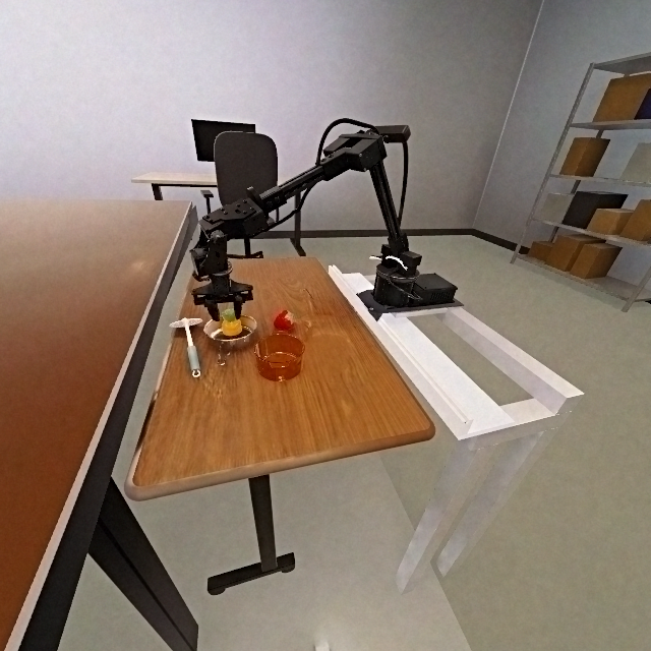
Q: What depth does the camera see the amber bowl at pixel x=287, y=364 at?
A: 0.438 meters
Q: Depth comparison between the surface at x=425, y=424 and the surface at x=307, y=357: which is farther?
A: the surface at x=307, y=357
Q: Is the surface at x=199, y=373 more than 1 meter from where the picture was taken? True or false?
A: false
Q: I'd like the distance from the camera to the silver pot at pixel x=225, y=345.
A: 0.512 meters
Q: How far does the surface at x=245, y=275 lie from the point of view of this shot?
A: 0.833 meters
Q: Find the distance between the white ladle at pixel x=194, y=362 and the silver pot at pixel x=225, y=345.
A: 0.060 meters
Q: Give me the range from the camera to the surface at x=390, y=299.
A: 0.665 meters
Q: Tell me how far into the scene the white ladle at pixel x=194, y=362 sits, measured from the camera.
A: 0.471 meters
